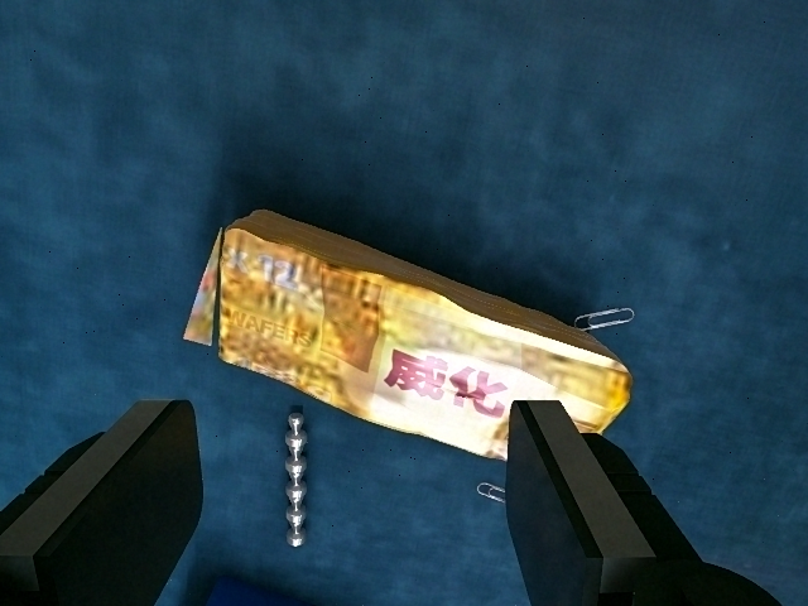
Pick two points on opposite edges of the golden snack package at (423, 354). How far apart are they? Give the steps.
Real span ~ 16.6 cm
Opposite edges: (221, 276), (608, 425)
Apparent span = sqrt((608 - 221)**2 + (425 - 276)**2) = 415 px
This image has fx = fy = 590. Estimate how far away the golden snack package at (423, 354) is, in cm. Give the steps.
Depth = focal length * real span / apparent span = 590 * 16.6 / 415 = 23.6 cm
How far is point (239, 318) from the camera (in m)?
0.236
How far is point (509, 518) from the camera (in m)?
0.092
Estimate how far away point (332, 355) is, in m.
0.239
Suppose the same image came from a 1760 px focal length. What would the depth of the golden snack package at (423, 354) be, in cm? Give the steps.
Depth = focal length * real span / apparent span = 1760 * 16.6 / 415 = 70.4 cm
